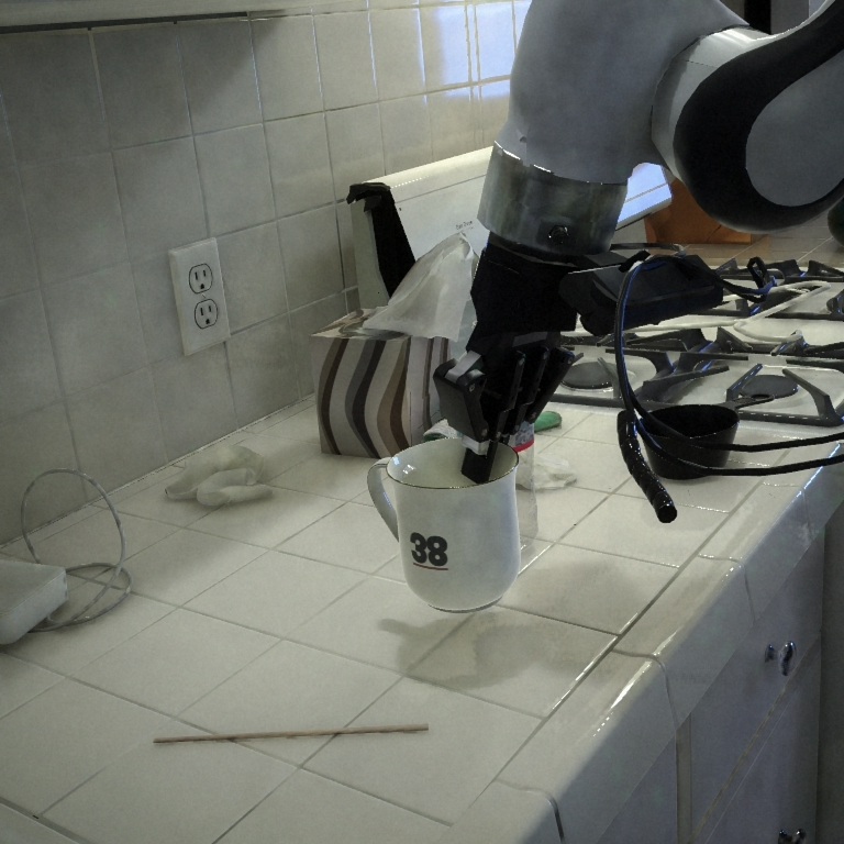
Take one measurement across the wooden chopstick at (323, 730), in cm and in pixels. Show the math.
True size ≈ 17.8 cm
Edge pixels: (154, 739), (428, 726)
Size in pixels = √((428 - 154)² + (739 - 726)²) = 274 px
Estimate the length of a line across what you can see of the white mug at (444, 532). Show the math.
True size ≈ 12.3 cm
Edge pixels: (442, 438), (446, 611)
Size in pixels = √((446 - 442)² + (611 - 438)²) = 173 px
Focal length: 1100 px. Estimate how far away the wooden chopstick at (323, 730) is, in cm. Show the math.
Distance = focal length × true size / size in pixels = 1100 × 17.8 / 274 = 71.5 cm
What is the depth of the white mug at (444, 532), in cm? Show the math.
Distance = focal length × true size / size in pixels = 1100 × 12.3 / 173 = 78.2 cm
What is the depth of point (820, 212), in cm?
59.9
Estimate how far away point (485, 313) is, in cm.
70.3
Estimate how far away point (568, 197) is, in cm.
65.3
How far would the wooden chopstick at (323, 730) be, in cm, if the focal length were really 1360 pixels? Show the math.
Distance = focal length × true size / size in pixels = 1360 × 17.8 / 274 = 88.4 cm
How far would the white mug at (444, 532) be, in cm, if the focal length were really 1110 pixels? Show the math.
Distance = focal length × true size / size in pixels = 1110 × 12.3 / 173 = 78.9 cm
